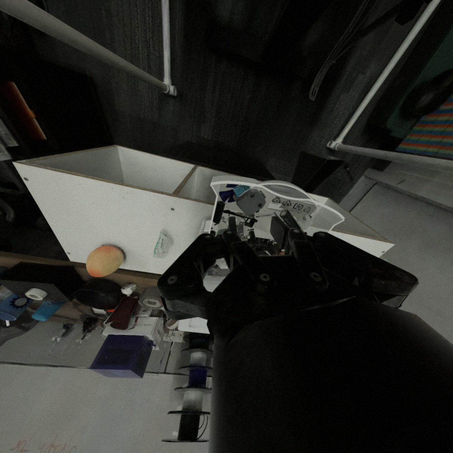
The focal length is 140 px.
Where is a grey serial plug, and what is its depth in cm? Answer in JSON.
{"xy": [248, 203], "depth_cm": 19.1}
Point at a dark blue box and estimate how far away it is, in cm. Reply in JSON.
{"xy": [121, 363], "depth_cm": 54.8}
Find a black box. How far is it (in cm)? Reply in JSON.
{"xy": [45, 280], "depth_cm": 51.6}
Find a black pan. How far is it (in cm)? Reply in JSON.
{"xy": [99, 293], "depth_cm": 67.9}
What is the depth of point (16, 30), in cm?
67.5
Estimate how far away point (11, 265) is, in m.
0.576
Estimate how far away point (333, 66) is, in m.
0.733
